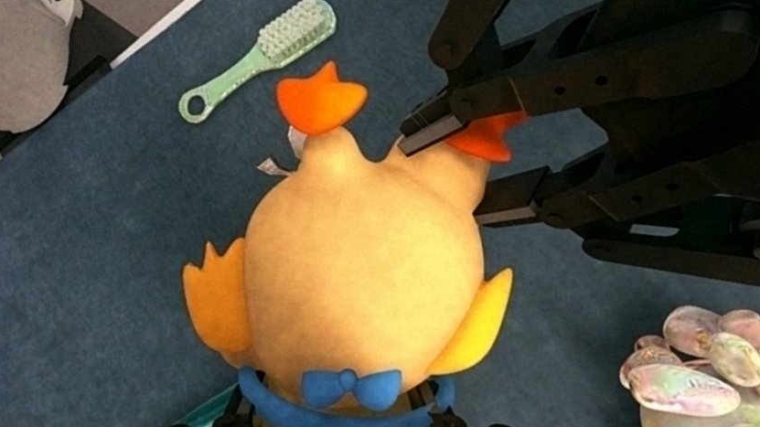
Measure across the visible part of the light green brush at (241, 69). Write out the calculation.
Real span ≈ 16.0 cm
Edges: (180, 112), (330, 7)
Span in the image = sqrt((330 - 180)^2 + (112 - 7)^2) = 183 px
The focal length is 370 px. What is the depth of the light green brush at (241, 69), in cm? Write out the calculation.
Distance = focal length * real span / span in the image = 370 * 16.0 / 183 = 32.3 cm
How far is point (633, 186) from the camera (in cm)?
10.0
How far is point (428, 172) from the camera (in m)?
0.156
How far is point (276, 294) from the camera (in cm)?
13.6
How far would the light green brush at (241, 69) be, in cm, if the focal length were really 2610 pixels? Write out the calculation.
Distance = focal length * real span / span in the image = 2610 * 16.0 / 183 = 228.2 cm
